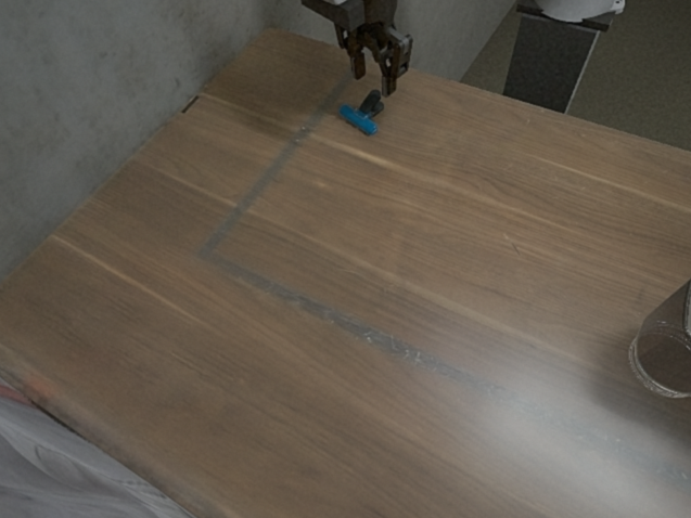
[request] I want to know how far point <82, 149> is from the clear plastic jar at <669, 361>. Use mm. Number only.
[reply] 794
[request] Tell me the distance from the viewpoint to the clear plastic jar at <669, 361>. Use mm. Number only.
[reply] 419
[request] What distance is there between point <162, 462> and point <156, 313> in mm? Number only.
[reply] 189
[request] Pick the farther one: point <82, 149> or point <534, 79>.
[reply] point <534, 79>
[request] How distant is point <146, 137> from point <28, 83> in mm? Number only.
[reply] 192
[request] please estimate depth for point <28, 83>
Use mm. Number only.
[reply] 598
